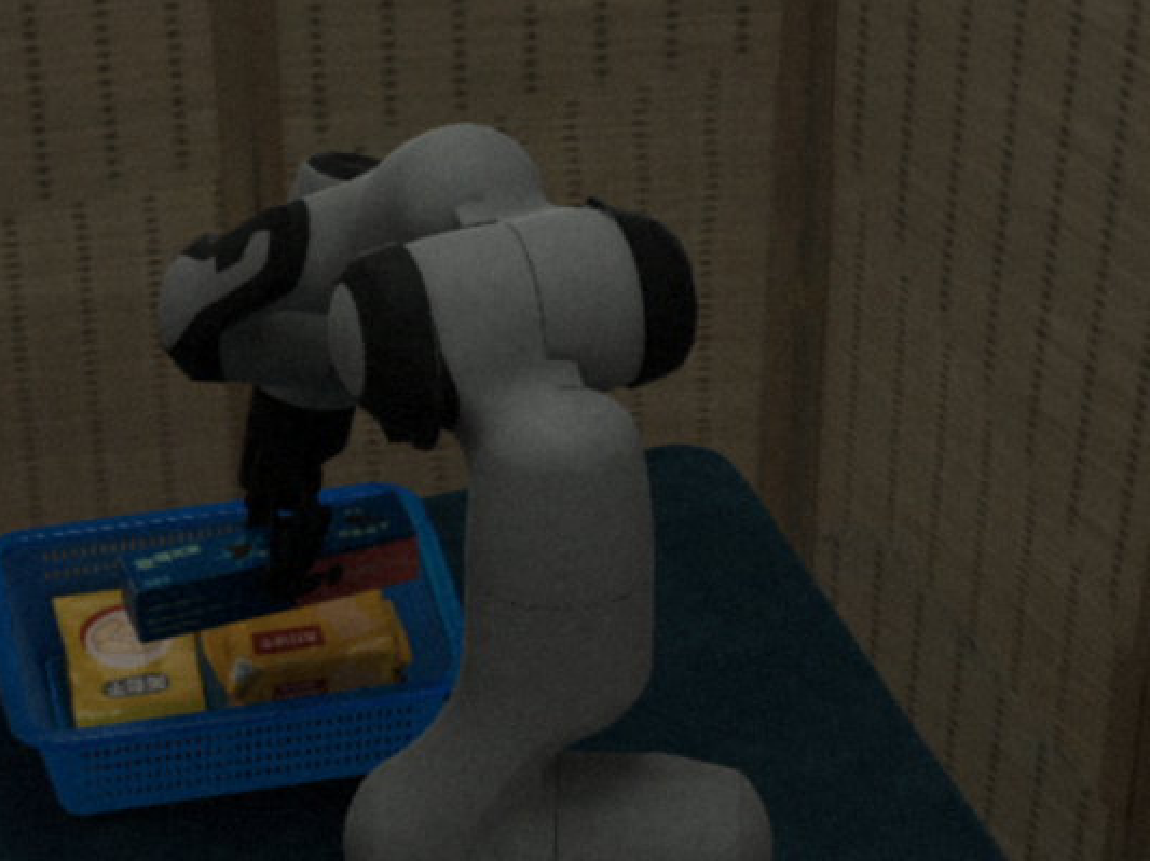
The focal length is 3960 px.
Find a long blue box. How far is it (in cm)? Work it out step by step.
Pixel: (352, 566)
Endpoints: (123, 601), (416, 532)
Apparent span = sqrt((416 - 123)^2 + (601 - 532)^2) = 301 px
Real span: about 22.0 cm
Depth = focal length * real span / apparent span = 3960 * 22.0 / 301 = 289.4 cm
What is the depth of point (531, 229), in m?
2.293
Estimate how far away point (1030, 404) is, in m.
3.531
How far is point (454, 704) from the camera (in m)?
2.336
